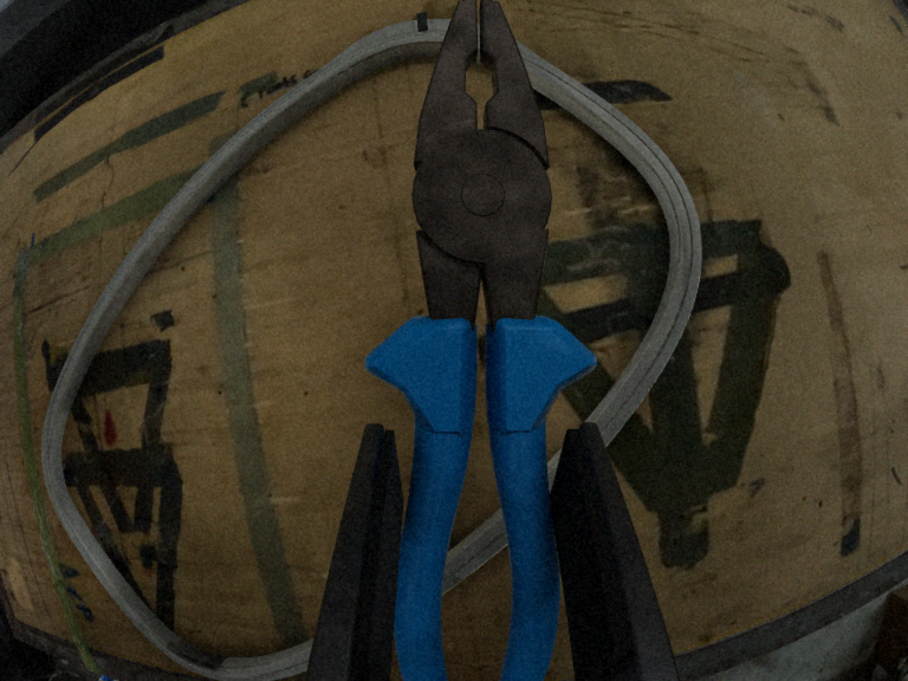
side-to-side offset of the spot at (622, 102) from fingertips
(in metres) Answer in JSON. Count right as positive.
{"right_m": 0.072}
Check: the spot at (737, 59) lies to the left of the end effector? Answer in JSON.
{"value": false}
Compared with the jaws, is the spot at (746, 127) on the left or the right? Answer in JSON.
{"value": "right"}
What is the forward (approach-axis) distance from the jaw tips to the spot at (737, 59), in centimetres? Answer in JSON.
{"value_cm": 16.1}
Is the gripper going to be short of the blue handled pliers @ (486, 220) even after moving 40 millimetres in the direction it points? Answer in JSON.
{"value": false}
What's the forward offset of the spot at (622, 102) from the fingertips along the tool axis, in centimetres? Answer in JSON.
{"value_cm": 14.2}
